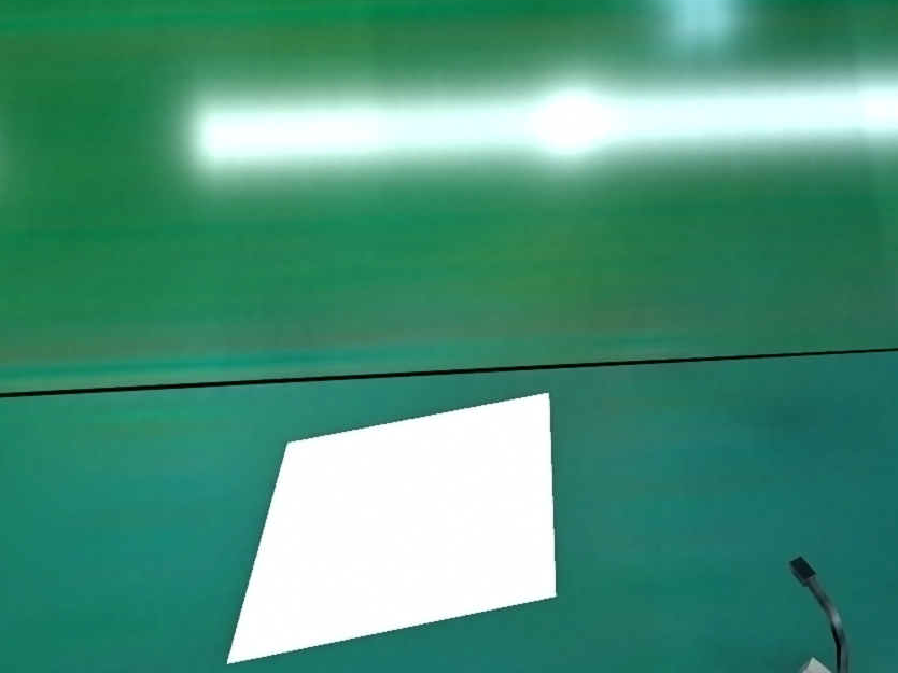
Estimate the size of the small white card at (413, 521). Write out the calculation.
Real size: about 4.8 cm
Edge pixels: (257, 553), (552, 494)
Size in pixels = sqrt((552 - 257)^2 + (553 - 494)^2) = 301 px
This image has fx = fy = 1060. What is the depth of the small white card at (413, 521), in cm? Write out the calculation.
Distance = focal length * real size / size in pixels = 1060 * 4.8 / 301 = 16.9 cm
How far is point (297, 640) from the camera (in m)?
0.165
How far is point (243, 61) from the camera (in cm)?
19.0
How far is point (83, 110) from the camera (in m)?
0.187
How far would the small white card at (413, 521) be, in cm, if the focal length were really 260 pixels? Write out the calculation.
Distance = focal length * real size / size in pixels = 260 * 4.8 / 301 = 4.1 cm
